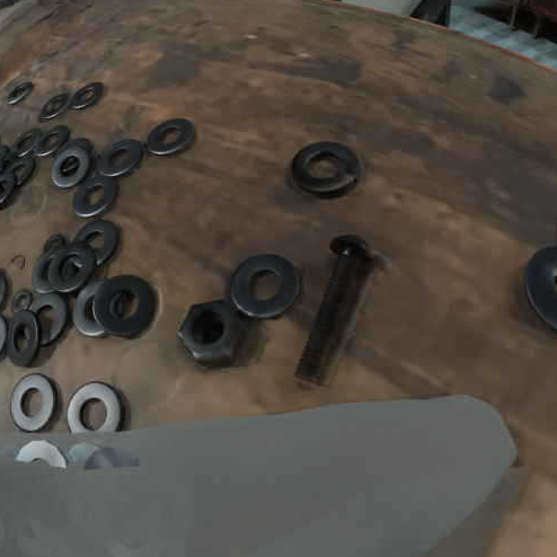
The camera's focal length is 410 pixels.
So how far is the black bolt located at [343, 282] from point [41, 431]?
8.3 centimeters
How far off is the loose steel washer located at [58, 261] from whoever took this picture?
10.6 centimeters
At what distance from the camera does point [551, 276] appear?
8.3 centimeters
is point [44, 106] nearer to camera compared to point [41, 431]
no
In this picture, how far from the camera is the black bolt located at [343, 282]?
8.7 centimeters
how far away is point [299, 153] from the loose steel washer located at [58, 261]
7.5 centimeters
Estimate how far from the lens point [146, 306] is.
9.8 centimeters
